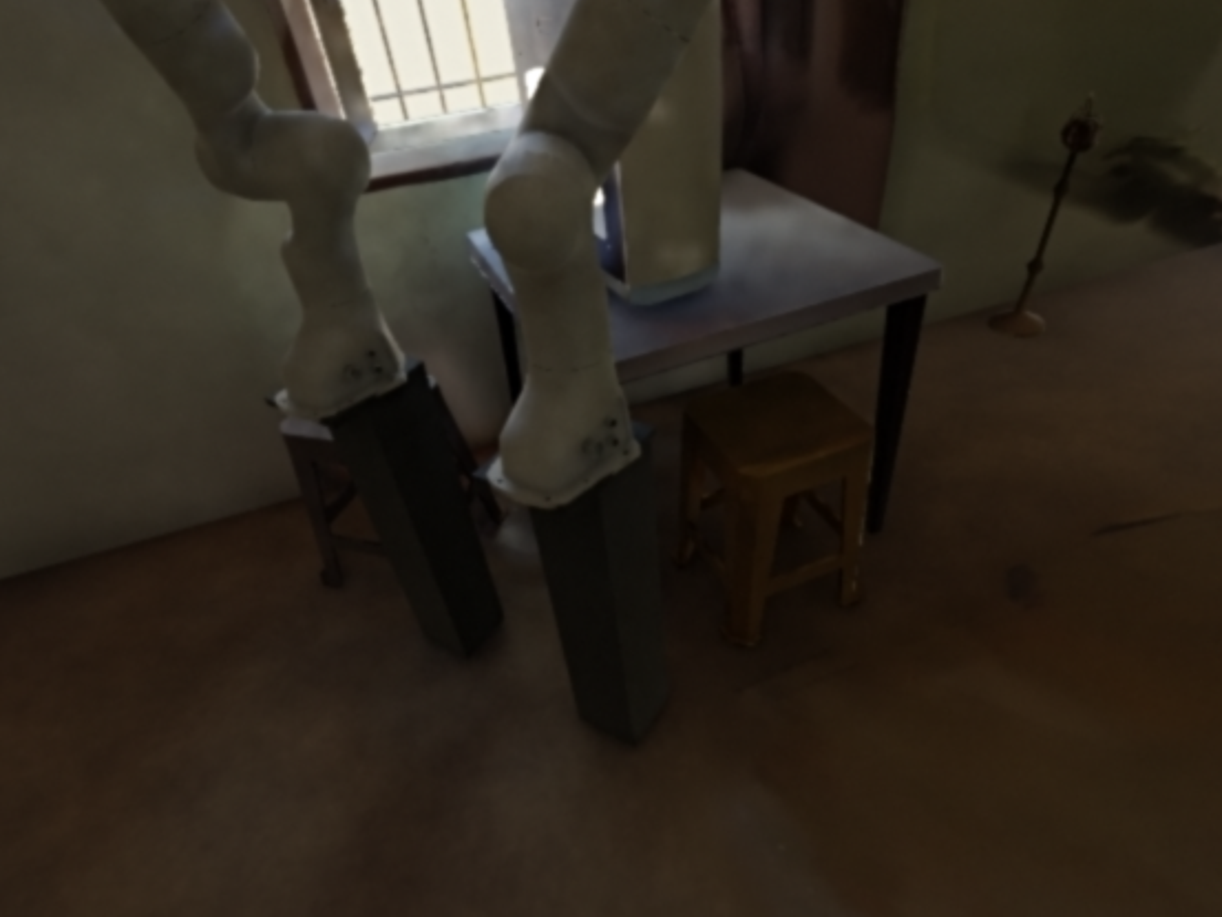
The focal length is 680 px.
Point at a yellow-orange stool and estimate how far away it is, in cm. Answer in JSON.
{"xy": [756, 429], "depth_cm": 136.6}
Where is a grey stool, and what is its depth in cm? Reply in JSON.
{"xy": [301, 438], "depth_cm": 150.8}
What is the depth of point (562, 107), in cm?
69.6
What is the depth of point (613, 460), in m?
0.917
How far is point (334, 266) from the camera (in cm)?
100.6
